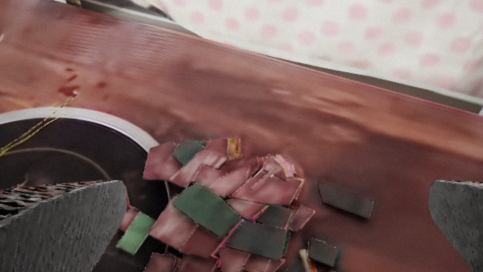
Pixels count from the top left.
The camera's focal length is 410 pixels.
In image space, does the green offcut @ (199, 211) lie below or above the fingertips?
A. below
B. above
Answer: A
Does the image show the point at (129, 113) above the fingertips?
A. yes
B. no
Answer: A
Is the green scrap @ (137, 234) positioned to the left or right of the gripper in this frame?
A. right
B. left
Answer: B
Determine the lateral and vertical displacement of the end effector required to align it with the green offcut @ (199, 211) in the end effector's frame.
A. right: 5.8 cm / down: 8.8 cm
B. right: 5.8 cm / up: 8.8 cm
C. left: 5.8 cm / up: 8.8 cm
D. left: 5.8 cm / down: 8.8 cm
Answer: D
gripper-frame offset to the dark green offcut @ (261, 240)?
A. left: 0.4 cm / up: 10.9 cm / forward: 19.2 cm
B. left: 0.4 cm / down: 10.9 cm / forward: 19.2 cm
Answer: B
